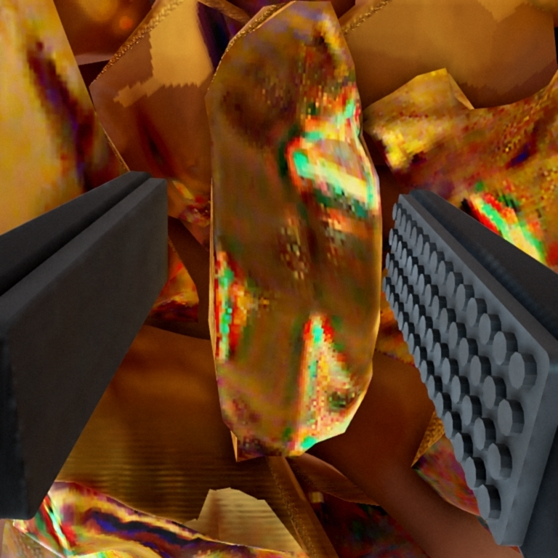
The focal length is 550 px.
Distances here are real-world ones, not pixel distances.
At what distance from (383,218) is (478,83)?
0.040m

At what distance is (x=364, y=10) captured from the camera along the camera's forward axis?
0.517 ft

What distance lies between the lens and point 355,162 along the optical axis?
0.117m

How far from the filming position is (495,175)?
4.32 inches

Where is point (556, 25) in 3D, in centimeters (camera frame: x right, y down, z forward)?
(7.6, -6.9, 15.0)

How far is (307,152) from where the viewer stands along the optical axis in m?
0.116

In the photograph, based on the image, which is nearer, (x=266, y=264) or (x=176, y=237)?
(x=266, y=264)

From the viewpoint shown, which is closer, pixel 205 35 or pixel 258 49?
pixel 258 49

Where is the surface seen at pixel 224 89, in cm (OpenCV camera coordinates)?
(-1.0, -3.7, 10.6)

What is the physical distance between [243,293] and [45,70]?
0.060m

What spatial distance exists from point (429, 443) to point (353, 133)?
0.077m

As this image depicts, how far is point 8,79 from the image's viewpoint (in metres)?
0.108

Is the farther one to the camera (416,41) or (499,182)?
(416,41)

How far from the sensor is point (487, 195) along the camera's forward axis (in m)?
0.110

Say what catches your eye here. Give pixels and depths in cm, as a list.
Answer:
- crumpled gold foil [263, 102]: 10.9 cm

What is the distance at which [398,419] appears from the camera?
0.157m

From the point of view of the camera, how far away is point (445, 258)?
0.072 meters

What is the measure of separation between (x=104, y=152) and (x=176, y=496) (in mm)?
70
